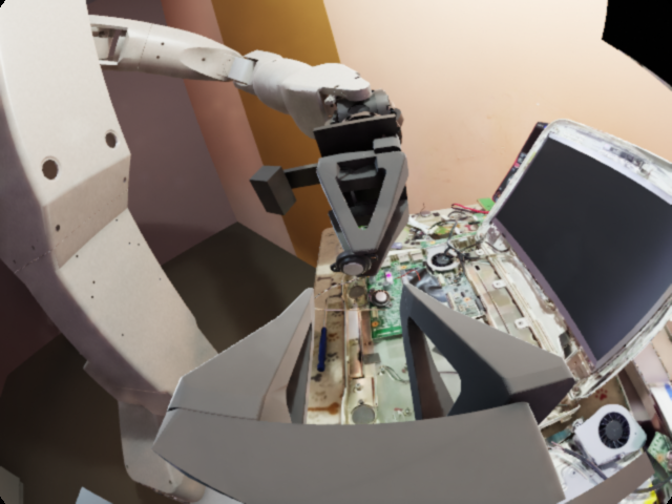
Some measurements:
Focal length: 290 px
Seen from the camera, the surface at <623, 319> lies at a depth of 13.4 cm.
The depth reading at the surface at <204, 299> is 174.4 cm.
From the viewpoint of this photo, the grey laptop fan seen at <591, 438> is 11.7 cm away.
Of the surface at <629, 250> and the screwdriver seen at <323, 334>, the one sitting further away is the screwdriver seen at <323, 334>.
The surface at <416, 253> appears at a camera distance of 37.7 cm.
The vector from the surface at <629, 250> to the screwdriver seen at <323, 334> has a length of 31.6 cm.
